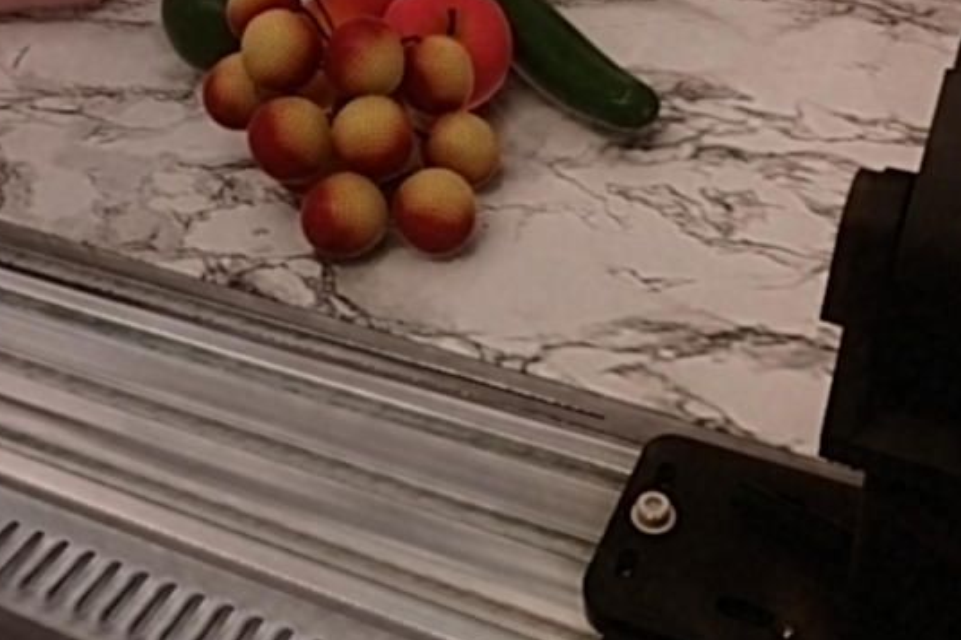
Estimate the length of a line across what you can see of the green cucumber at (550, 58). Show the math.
Actual size ≈ 3.7 cm
Edges: (530, 82), (577, 27)
Size in pixels = sqrt((577 - 530)^2 + (82 - 27)^2) = 72 px
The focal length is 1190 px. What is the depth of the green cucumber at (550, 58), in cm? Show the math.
Depth = focal length * actual size / size in pixels = 1190 * 3.7 / 72 = 61.2 cm
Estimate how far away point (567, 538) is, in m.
0.384
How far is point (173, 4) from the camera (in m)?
0.600
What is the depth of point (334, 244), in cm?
48.3
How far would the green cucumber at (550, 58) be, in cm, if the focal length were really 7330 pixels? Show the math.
Depth = focal length * actual size / size in pixels = 7330 * 3.7 / 72 = 376.7 cm
